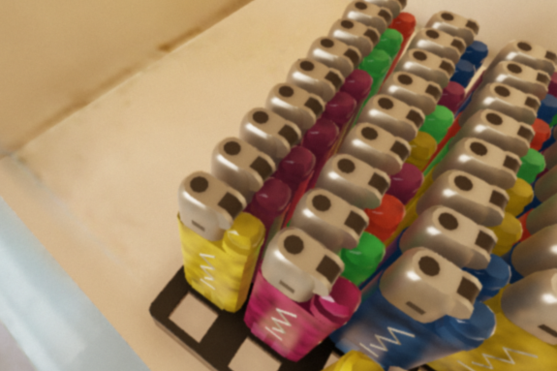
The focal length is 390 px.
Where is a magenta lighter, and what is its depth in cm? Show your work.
Pixel: (285, 294)
Opposite edges: (258, 266), (338, 327)
Apparent size = √((338 - 258)² + (327 - 266)²) = 101 px
True size ≈ 2.3 cm
Depth = focal length × true size / apparent size = 390 × 2.3 / 101 = 8.9 cm
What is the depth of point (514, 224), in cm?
9.8
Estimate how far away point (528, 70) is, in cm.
12.4
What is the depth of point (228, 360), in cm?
13.1
